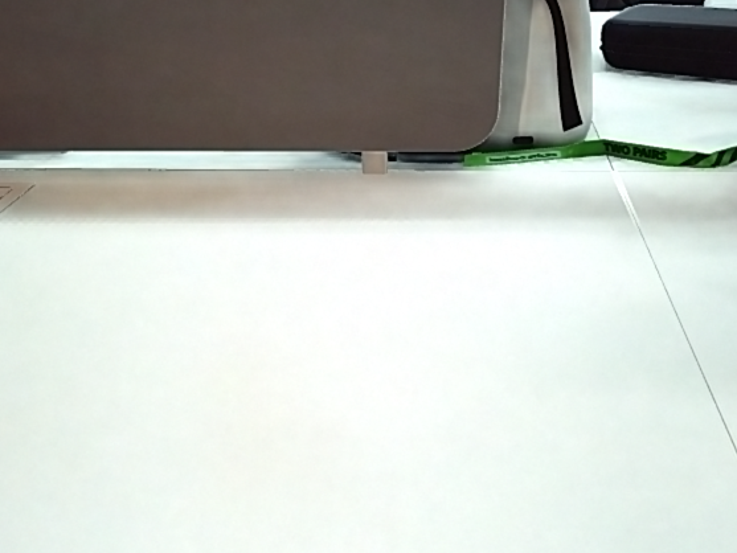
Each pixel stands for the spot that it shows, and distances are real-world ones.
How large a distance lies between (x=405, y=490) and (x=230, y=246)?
11.29 inches

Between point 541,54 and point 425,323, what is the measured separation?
1.099ft

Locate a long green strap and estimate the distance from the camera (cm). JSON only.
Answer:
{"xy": [647, 152], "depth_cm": 72.4}

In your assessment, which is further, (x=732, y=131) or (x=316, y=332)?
(x=732, y=131)

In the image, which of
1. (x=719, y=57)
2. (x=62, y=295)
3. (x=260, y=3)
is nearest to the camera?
(x=62, y=295)

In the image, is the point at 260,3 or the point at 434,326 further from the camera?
the point at 260,3

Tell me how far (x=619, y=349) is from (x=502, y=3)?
31.2 centimetres

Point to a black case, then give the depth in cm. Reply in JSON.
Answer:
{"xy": [720, 52], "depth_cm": 93.5}

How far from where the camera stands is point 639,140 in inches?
30.71

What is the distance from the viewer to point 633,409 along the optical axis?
414mm

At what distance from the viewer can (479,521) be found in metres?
0.345

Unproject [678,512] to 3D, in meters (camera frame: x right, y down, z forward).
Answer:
(0.129, 0.099, 0.349)

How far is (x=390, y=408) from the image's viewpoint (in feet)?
1.373

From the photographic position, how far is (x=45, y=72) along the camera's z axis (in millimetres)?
708

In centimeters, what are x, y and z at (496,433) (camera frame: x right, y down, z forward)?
(6.2, 7.6, 39.9)

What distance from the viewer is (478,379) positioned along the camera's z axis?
0.440 m

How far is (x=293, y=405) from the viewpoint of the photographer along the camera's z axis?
0.422 meters

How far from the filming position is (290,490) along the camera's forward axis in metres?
0.364

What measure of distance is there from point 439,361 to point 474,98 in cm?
30.1
